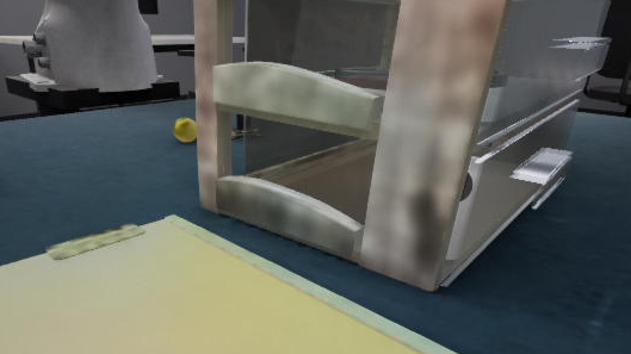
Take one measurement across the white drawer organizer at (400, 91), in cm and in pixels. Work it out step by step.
Physical span ≈ 22.5 cm
Opposite edges: (195, 113), (575, 113)
Span in the image = 575 - 195 = 380 px
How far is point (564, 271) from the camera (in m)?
0.215
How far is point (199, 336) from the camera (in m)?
0.158
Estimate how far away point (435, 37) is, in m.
0.165
